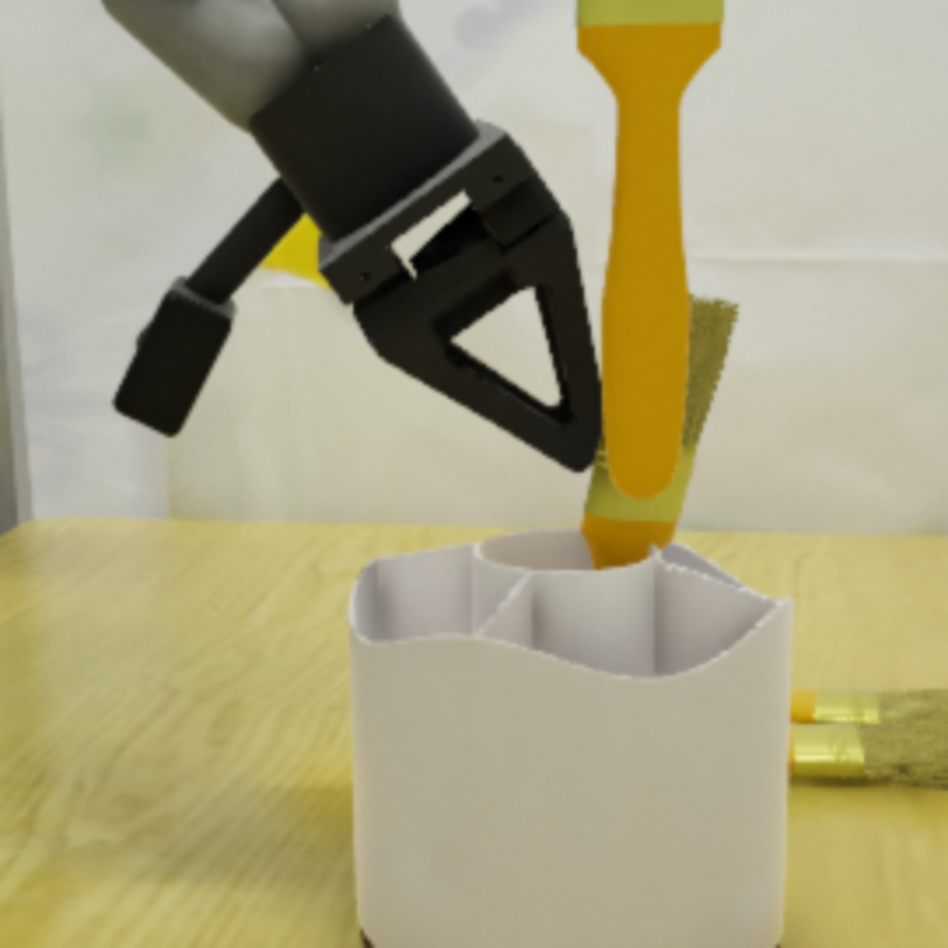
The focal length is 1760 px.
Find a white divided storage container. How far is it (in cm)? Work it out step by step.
Position in the image: (557, 753)
Endpoints: (353, 780), (786, 780)
Apparent size = 786 - 353 = 433 px
True size ≈ 11.7 cm
Distance = focal length × true size / apparent size = 1760 × 11.7 / 433 = 47.6 cm
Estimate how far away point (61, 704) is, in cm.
73.7
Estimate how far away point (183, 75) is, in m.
0.53
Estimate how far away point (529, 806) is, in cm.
44.7
